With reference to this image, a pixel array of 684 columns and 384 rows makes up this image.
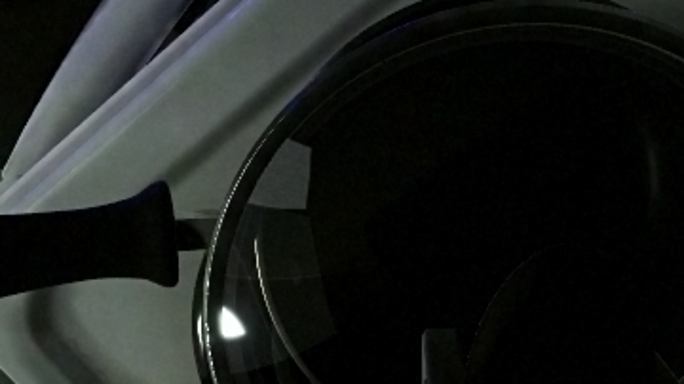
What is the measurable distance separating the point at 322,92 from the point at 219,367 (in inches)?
2.79

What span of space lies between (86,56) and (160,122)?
0.087 metres

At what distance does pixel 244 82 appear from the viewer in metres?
0.297

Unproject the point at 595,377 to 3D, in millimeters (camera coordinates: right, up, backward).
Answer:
(45, -33, -135)

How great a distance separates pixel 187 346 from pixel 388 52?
0.205 m

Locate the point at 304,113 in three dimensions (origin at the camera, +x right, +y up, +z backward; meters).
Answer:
(-0.008, 0.017, -0.171)

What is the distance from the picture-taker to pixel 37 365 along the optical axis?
33.1cm

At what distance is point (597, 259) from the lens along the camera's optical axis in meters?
0.132

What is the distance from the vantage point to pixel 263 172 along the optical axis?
17.5 centimetres

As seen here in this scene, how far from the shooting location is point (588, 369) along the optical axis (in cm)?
13.5

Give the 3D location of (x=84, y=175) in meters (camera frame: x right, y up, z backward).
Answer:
(-0.101, 0.006, -0.309)

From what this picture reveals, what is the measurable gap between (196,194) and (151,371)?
0.083 metres

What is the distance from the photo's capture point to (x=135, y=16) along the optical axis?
360 millimetres

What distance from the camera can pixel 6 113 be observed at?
1.582 feet

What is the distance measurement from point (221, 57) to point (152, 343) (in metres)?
0.125

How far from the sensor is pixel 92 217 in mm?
236

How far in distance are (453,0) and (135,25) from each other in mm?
193

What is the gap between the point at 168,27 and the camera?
0.368 meters
